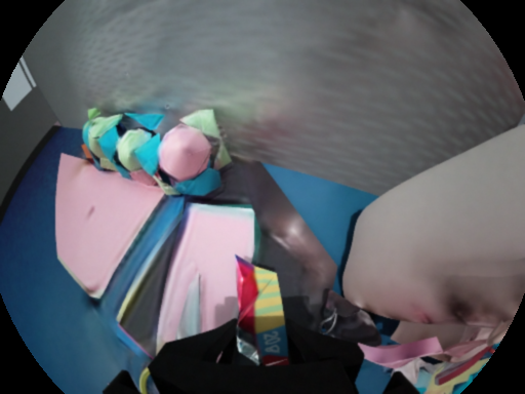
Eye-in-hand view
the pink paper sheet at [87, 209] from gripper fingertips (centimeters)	34
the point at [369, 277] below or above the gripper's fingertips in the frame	above
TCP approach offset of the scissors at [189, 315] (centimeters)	4
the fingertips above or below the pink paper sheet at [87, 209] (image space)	below
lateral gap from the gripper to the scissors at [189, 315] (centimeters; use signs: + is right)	-8
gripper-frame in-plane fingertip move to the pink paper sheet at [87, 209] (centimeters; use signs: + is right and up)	(-31, 8)
